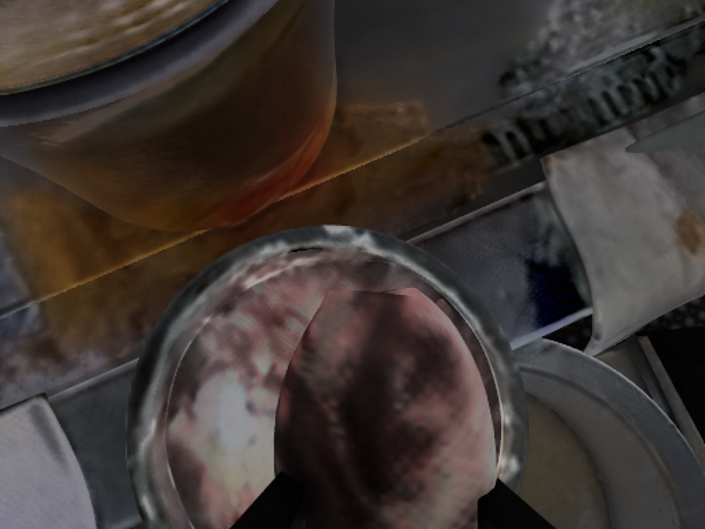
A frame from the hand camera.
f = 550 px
the white cloth at pixel (609, 205) vs the surface at (221, 397) closest: the surface at (221, 397)
the surface at (44, 94) to the white cloth at pixel (609, 205) dist: 265 mm
the surface at (398, 459) / the surface at (391, 436) distance: 4 mm
dist the surface at (284, 459) to the surface at (221, 397): 139 mm
the surface at (189, 70) to the surface at (193, 221) straight line: 175 mm
